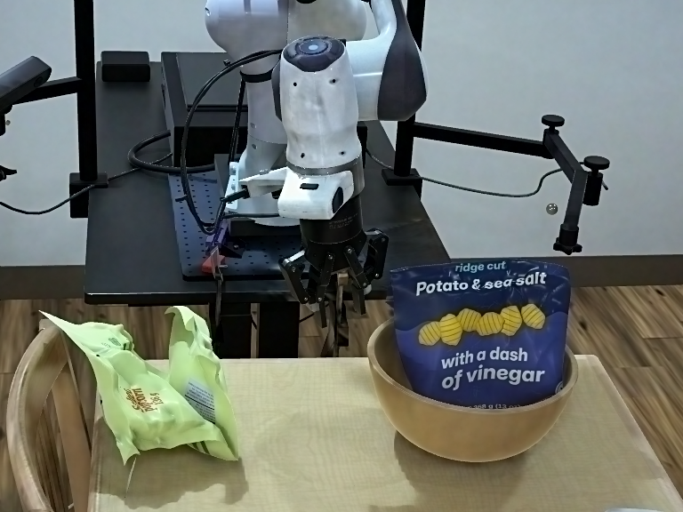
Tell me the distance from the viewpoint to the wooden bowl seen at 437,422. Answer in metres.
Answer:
1.62
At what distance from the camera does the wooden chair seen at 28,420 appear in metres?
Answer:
1.59
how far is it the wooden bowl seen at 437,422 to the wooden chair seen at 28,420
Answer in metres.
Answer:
0.50
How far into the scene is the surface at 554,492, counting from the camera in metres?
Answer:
1.67
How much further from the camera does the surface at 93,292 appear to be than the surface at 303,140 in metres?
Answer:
0.55
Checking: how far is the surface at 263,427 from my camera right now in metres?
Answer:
1.77
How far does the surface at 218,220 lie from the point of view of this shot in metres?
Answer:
1.55
